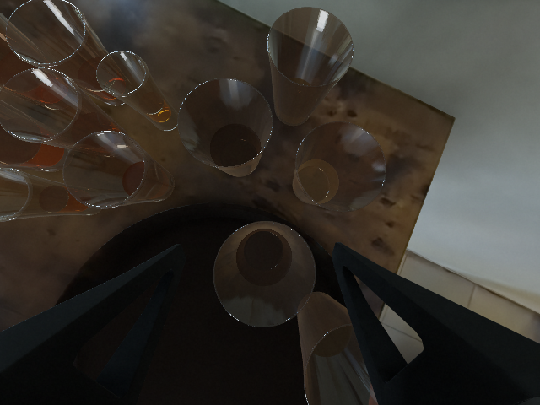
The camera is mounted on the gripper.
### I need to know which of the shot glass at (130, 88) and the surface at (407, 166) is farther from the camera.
surface at (407, 166)

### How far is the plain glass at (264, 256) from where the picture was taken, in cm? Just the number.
17.1

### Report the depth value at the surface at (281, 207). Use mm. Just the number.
215

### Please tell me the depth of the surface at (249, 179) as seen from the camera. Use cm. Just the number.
21.6

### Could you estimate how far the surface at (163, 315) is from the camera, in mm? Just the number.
86

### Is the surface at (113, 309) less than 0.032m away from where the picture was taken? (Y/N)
N

